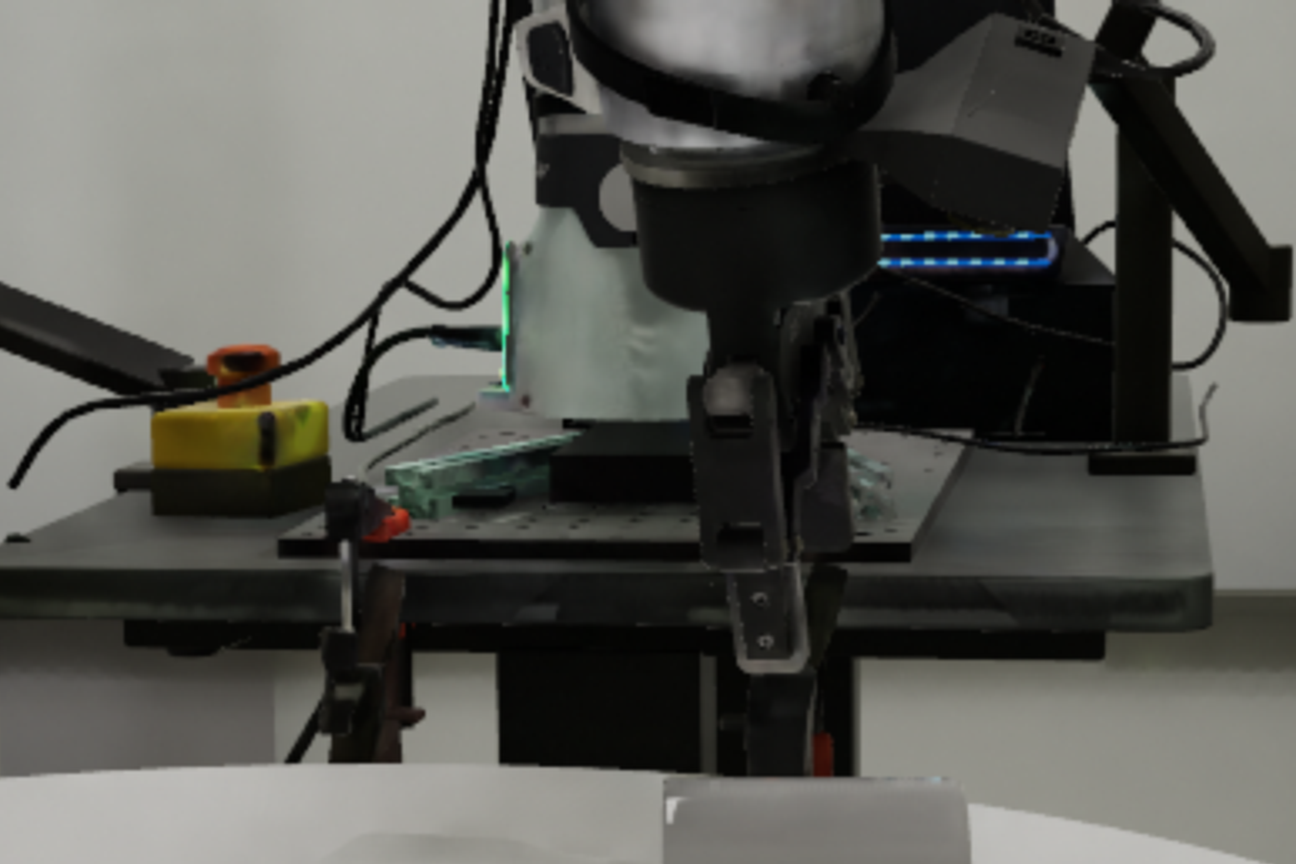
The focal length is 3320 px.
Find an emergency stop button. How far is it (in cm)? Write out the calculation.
Location: (232, 437)
Edge pixels: (150, 450), (328, 450)
Size in pixels = 328 - 150 = 178 px
Actual size ≈ 9.8 cm
Depth = focal length * actual size / size in pixels = 3320 * 9.8 / 178 = 182.8 cm
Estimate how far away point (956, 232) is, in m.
2.017
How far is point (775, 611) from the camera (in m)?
1.017
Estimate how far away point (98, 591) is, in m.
1.590
